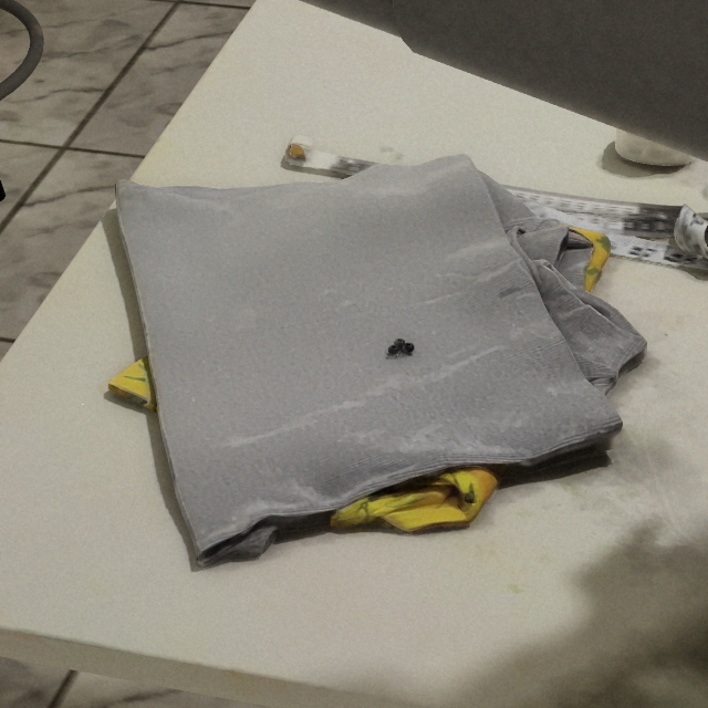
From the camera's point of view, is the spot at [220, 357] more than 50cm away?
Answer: Yes.
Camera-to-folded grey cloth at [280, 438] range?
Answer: About 122cm.
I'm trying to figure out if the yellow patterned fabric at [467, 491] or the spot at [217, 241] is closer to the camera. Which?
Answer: The yellow patterned fabric at [467, 491].
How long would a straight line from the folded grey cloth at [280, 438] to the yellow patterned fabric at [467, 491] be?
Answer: About 11cm.
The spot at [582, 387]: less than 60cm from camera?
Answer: No.
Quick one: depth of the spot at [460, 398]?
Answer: About 124cm.
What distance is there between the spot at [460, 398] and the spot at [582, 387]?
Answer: About 7cm.
